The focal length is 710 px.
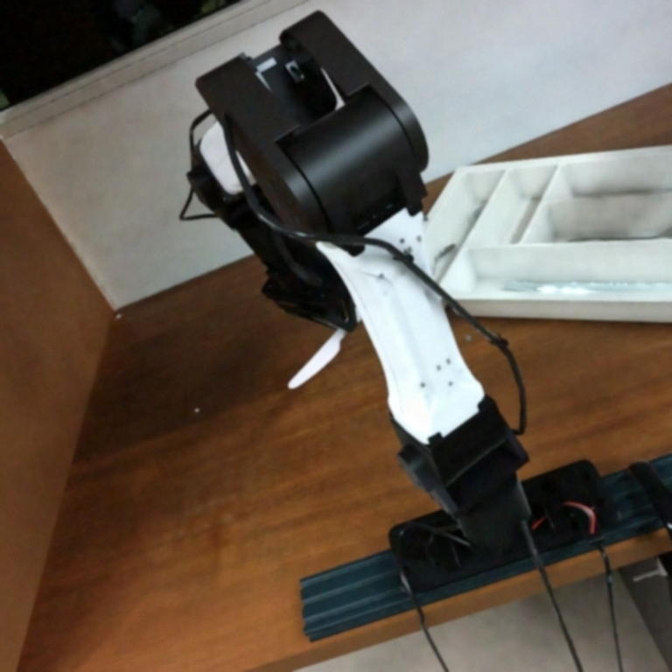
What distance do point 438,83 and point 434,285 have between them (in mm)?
806

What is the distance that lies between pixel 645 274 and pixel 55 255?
918mm

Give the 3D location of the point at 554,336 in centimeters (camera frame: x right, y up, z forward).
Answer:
(26.3, -0.1, 86.0)

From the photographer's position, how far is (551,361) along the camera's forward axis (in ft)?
2.721

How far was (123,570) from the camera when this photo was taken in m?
0.835

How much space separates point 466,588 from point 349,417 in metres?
0.290

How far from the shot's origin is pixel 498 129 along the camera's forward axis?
4.051 ft

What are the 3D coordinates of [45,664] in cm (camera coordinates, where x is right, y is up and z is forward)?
(-31.4, -35.6, 77.3)

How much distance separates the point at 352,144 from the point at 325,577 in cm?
45.4

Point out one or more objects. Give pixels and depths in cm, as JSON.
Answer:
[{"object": "plastic knife", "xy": [327, 353], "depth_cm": 81.5}]

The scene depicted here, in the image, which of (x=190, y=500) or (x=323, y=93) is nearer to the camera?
(x=323, y=93)

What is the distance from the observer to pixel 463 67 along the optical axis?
1.168 m

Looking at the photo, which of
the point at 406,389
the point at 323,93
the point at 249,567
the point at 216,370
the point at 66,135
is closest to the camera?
the point at 323,93

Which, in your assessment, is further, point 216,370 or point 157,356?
point 157,356

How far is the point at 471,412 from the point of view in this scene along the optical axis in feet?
1.837

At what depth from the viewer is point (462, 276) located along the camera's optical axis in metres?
0.976

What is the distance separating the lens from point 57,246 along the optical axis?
1.223 m

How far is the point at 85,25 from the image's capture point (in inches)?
44.12
